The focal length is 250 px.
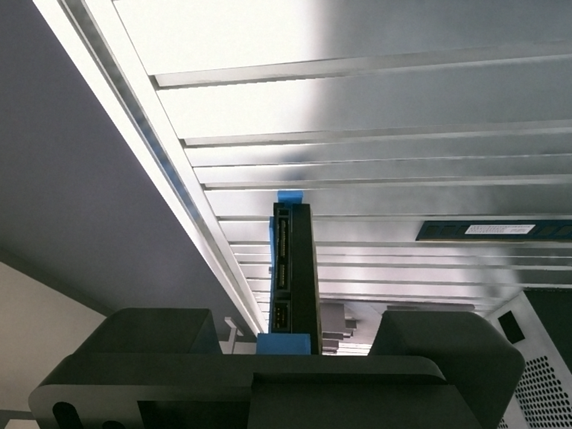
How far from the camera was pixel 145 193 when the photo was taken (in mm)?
1323

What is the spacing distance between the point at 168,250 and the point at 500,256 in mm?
1861

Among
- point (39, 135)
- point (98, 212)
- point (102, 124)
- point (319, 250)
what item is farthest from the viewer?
point (98, 212)

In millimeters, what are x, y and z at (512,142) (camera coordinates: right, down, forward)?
(138, -44, 151)

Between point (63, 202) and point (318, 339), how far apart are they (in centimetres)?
188.0

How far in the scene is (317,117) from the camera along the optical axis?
0.148 m

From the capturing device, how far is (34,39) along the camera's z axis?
0.804 m

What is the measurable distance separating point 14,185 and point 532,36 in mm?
2026

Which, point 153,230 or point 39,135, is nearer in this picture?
point 39,135

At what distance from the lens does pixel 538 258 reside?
24.0 cm

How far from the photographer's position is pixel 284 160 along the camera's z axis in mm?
174

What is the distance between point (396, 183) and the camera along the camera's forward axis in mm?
187

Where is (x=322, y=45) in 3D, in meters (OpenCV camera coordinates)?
(0.018, -0.082, 0.121)

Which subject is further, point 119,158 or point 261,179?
point 119,158

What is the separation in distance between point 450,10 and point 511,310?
35.6 cm

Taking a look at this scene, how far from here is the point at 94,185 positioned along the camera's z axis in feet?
4.295

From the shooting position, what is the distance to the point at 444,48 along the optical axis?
0.118 m

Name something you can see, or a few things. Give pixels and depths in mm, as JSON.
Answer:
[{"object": "memory module", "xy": [488, 230], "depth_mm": 208}, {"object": "hard disk", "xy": [302, 302], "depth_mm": 104}]
